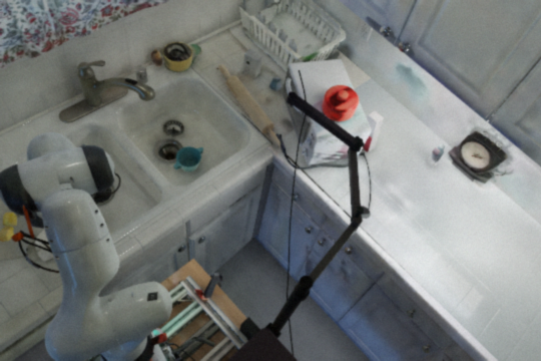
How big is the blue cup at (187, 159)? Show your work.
Physical size ~ 10.4 cm
Endpoints: (185, 171), (191, 146)
Size in the image = sqrt((191 - 185)**2 + (171 - 146)**2) = 26 px
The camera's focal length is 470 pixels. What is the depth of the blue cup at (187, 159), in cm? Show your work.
Distance from the camera = focal length * physical size / size in the image = 470 * 10.4 / 26 = 188.0 cm
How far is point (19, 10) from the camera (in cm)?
127.4
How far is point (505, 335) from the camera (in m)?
1.60
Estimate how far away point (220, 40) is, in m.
2.02
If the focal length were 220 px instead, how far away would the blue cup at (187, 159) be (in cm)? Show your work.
Distance from the camera = focal length * physical size / size in the image = 220 * 10.4 / 26 = 88.0 cm
